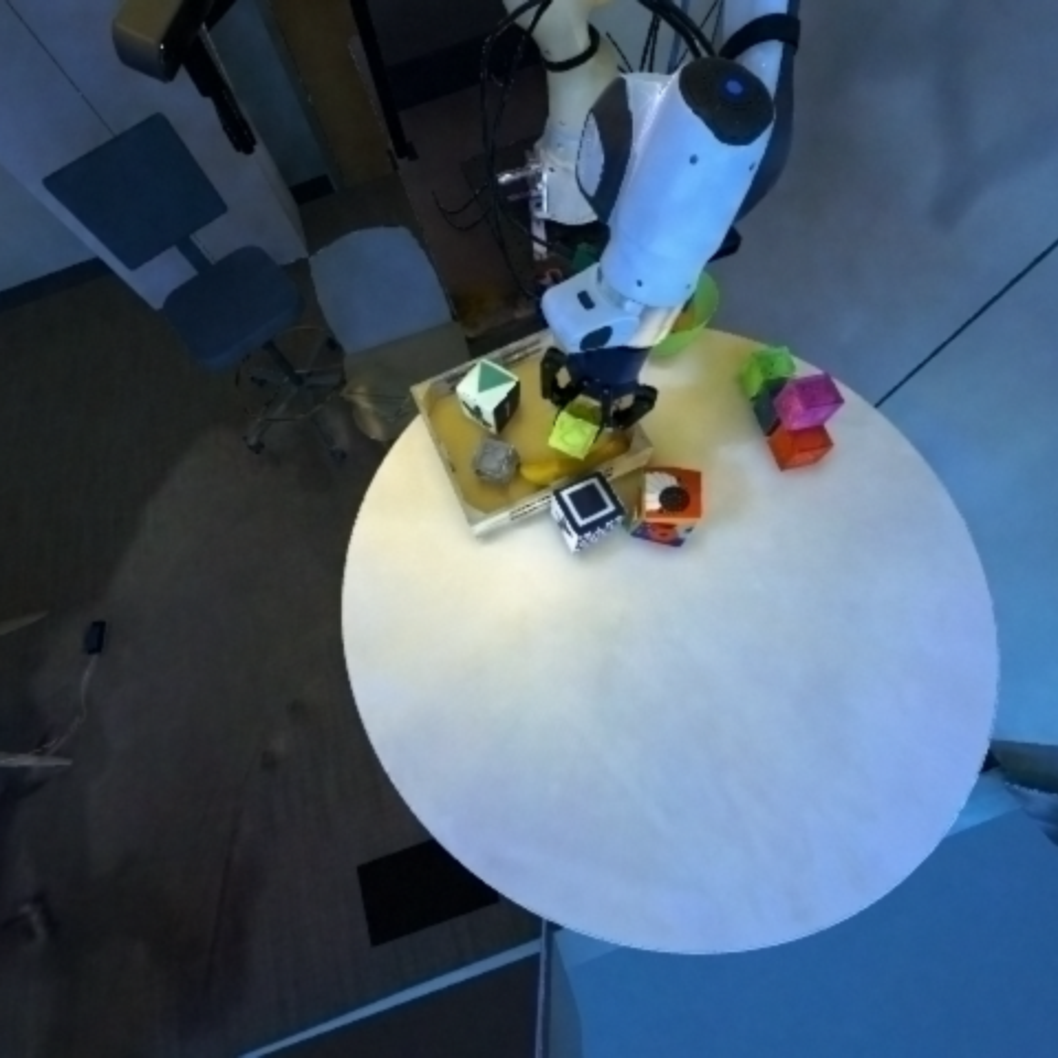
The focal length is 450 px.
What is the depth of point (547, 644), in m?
0.647
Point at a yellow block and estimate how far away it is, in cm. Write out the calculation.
Position in the image: (567, 426)
Endpoints: (566, 451), (587, 401)
Apparent span = √((587 - 566)² + (451 - 401)²) = 54 px
True span ≈ 7.4 cm
Depth = focal length × true span / apparent span = 450 × 7.4 / 54 = 61.7 cm
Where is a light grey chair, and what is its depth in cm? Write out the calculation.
Position in the image: (391, 298)
Endpoints: (330, 327), (440, 288)
Apparent span = √((440 - 330)² + (327 - 288)²) = 117 px
True span ≈ 40.2 cm
Depth = focal length × true span / apparent span = 450 × 40.2 / 117 = 154.6 cm
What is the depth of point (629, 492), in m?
0.711
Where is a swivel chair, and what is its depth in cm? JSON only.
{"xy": [115, 190], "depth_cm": 137.9}
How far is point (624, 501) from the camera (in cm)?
70.7
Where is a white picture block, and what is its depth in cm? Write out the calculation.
Position in the image: (499, 400)
Endpoints: (463, 377), (515, 411)
Apparent span = √((515 - 463)² + (411 - 377)²) = 62 px
True span ≈ 10.2 cm
Depth = focal length × true span / apparent span = 450 × 10.2 / 62 = 74.0 cm
